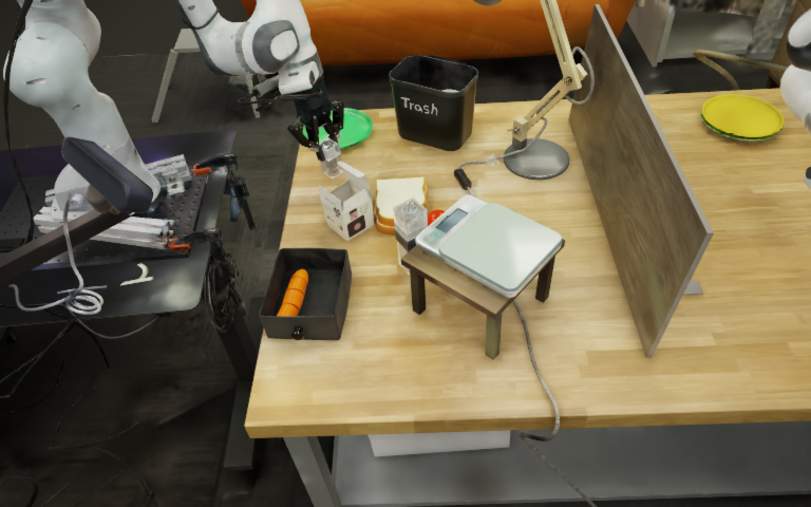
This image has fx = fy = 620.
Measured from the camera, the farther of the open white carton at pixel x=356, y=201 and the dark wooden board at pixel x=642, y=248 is the open white carton.
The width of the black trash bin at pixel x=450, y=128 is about 0.19 m.
